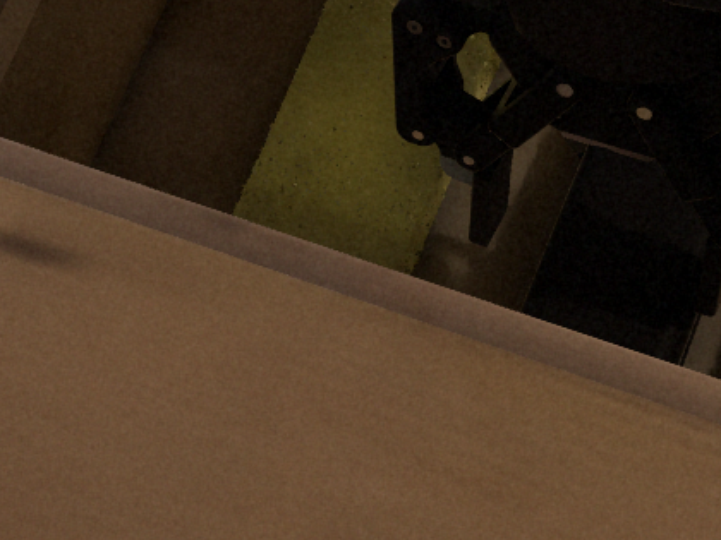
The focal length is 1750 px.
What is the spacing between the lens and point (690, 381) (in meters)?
0.47

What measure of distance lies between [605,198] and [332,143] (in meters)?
0.10

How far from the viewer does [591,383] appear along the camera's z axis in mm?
441

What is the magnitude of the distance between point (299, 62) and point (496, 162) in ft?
0.44

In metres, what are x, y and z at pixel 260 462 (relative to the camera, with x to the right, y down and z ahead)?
(-0.025, 0.049, 0.444)

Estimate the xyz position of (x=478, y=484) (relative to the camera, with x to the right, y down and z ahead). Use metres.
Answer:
(0.029, 0.053, 0.435)

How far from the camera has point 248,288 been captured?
46.0 cm

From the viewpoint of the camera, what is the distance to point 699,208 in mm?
542

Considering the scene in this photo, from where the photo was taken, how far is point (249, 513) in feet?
1.44

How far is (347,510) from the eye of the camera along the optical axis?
43.7 centimetres

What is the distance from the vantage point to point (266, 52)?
68.8 centimetres

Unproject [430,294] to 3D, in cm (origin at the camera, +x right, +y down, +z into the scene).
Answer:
(1.9, 0.7, 48.3)

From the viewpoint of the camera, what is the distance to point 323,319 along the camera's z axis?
45.4 cm

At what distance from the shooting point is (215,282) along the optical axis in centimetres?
46.1
